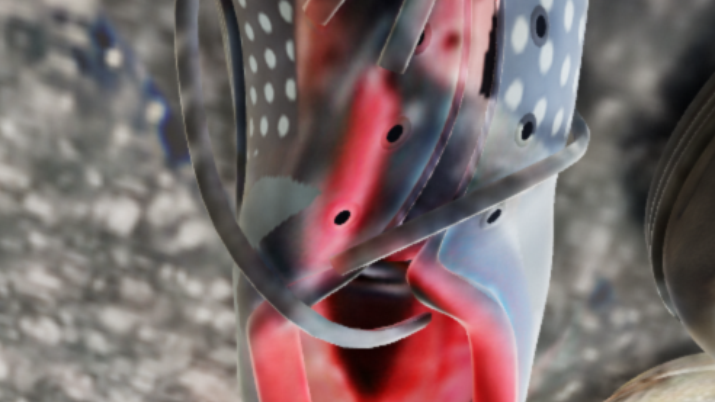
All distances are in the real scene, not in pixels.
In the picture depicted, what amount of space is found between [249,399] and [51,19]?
0.118 metres

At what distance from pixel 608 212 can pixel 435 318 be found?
0.190 ft

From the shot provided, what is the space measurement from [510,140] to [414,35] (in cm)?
2.6

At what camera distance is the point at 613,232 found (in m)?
0.193

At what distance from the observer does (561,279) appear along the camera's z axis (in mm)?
203

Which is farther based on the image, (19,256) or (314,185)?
(19,256)

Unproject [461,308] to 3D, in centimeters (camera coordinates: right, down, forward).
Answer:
(1.9, 2.0, 12.4)

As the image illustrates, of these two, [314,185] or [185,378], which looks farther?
[185,378]

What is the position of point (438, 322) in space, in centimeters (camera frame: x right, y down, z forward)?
(2.3, 3.5, 19.5)

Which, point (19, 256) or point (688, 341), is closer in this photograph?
point (688, 341)

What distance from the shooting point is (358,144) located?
12.3cm

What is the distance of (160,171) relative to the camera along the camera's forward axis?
0.686 feet

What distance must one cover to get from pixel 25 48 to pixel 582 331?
0.604 ft

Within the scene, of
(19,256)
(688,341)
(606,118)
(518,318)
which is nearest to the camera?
(518,318)

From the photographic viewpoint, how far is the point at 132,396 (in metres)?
0.252

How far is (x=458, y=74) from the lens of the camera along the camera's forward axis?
0.393 feet

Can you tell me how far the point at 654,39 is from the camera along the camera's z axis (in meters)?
0.170

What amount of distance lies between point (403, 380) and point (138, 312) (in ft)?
0.309

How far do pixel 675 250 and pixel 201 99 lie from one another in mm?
109

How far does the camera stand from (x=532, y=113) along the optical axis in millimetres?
124

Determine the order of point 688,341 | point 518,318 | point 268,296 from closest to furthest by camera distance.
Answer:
point 268,296, point 518,318, point 688,341

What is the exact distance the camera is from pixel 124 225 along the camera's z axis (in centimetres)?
22.0

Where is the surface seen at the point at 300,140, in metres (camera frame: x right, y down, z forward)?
(-0.011, -0.012, 0.135)
